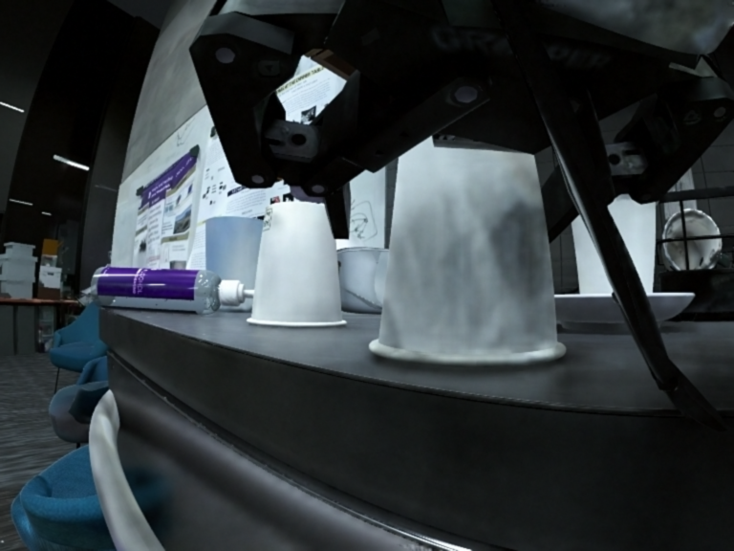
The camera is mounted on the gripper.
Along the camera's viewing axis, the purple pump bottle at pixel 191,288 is 34.2 centimeters out.
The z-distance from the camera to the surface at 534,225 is 11.9 centimeters.
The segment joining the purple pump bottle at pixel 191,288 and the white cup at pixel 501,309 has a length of 31.8 centimeters.
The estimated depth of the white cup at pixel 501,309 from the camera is 11.0 centimeters.
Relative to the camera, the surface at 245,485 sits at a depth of 12.6 centimeters.
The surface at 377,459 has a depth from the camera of 9.4 centimeters.
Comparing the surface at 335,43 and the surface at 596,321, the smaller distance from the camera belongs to the surface at 335,43.
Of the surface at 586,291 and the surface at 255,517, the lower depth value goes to the surface at 255,517.
